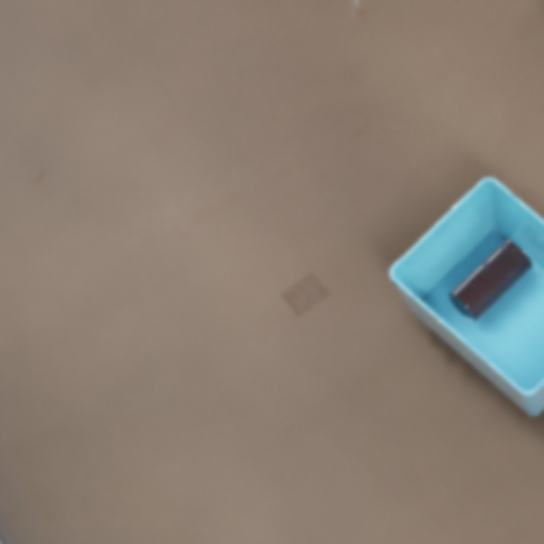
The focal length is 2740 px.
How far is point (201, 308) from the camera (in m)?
2.035
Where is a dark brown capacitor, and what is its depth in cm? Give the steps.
Position in the image: (494, 283)
Endpoints: (459, 311), (522, 249)
Span in pixels = sqrt((522 - 459)^2 + (311 - 249)^2) = 88 px
Physical span ≈ 6.5 cm
Distance from the camera = focal length * physical span / span in pixels = 2740 * 6.5 / 88 = 202.4 cm
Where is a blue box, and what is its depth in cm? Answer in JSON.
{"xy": [521, 359], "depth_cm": 201.1}
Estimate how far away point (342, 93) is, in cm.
210.8
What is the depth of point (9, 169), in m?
2.085
